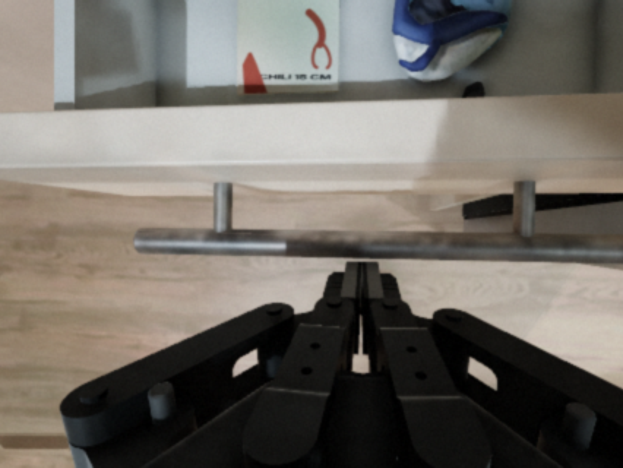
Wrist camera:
Query: Estimate the left/right move needed to align the gripper with the surface at column 227, row 195. (in cm) Return JSON. Count right as positive.
Result: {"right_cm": -5.9}
Query: State the lateral offset of the surface at column 72, row 75 with respect to the gripper tips. (in cm) Return JSON. Use signs: + is right.
Result: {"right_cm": -11.9}
Query: In the gripper's camera frame: up or down to point at the surface at column 72, row 75? Return JSON.
Result: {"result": "up"}
Query: how far do I still have to push forward to be even with the surface at column 227, row 195
(in cm) Return JSON.
Result: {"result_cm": 1.3}
Query: Depth of the surface at column 72, row 75 from the viewer, in cm? Return JSON.
Result: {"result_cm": 14.7}
